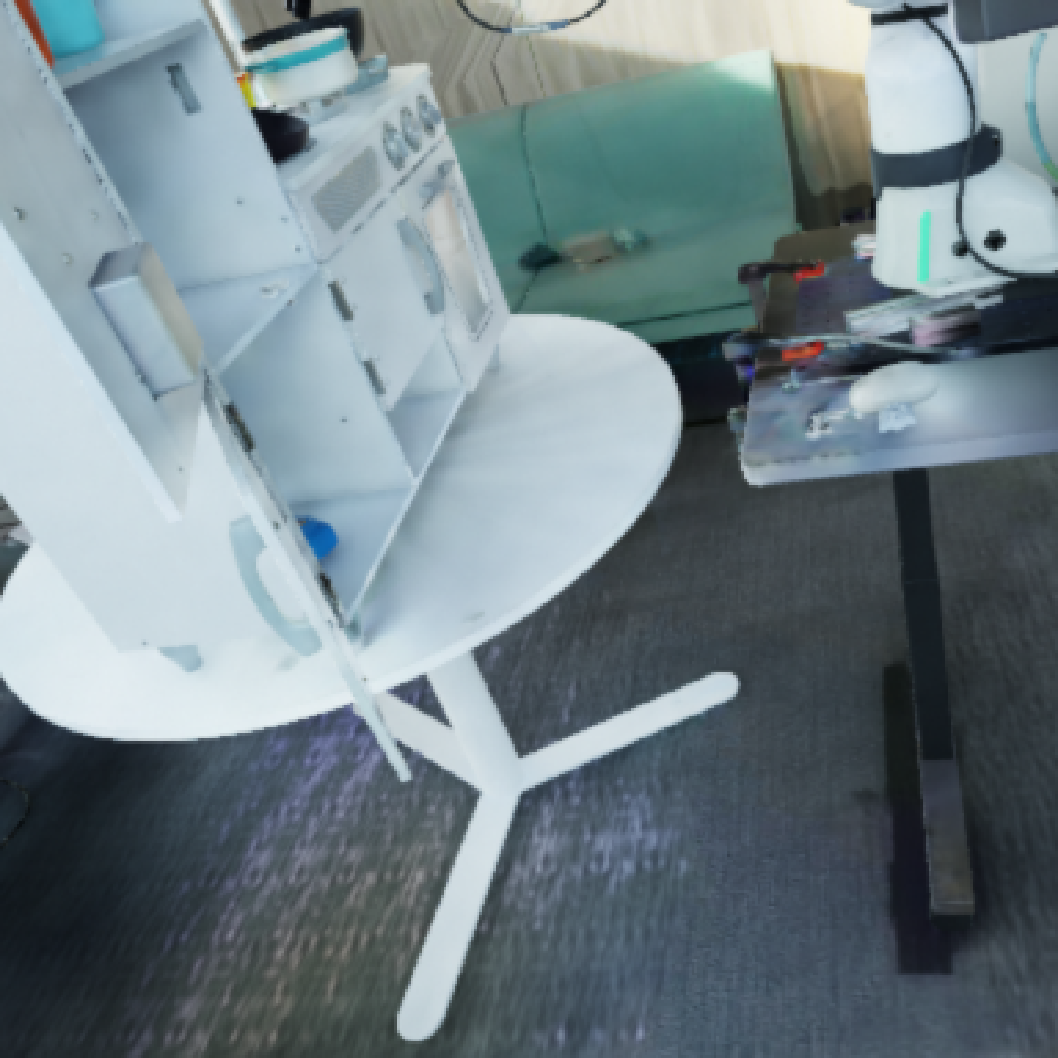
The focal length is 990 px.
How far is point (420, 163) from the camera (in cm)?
134.6
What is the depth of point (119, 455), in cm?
92.2
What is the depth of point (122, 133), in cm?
98.9
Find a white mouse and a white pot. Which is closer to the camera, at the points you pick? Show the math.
White mouse: at (910, 387), depth ≈ 94.2 cm
White pot: at (296, 64), depth ≈ 119.6 cm
Comparison: 94.2 < 119.6
Closer: white mouse
